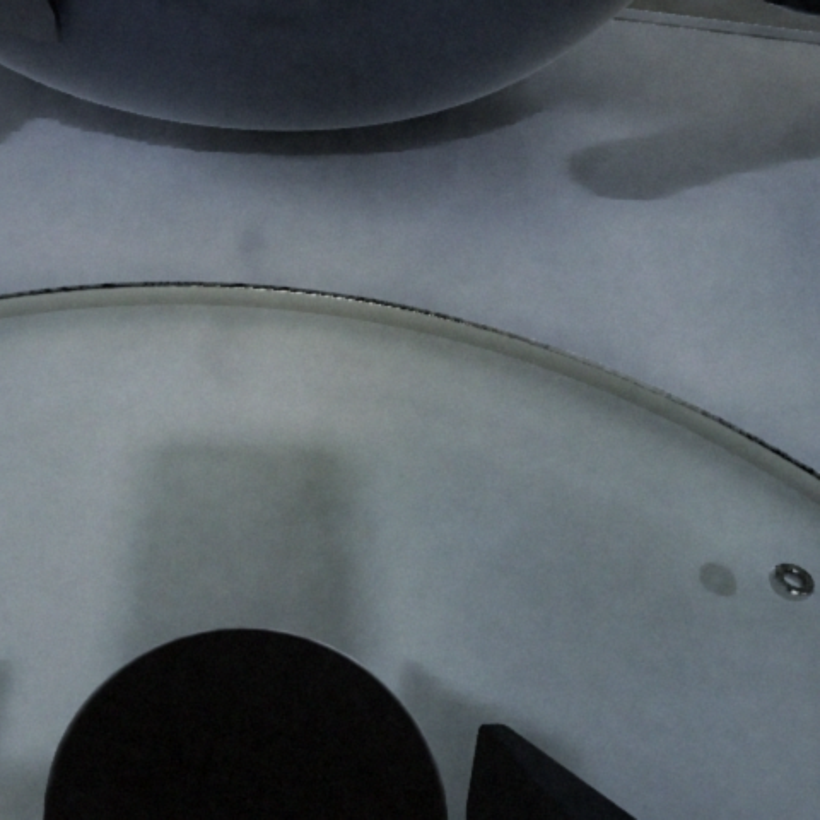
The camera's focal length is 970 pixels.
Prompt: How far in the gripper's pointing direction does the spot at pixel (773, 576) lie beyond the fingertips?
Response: It's 51 millimeters.

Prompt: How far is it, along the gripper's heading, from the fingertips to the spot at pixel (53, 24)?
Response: 182 millimeters or so.

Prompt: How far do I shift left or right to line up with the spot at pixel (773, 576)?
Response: Approximately 97 millimeters right.

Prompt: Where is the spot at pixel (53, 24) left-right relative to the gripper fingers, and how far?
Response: 38 millimeters left, more or less.

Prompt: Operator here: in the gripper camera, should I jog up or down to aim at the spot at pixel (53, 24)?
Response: Direction: up.

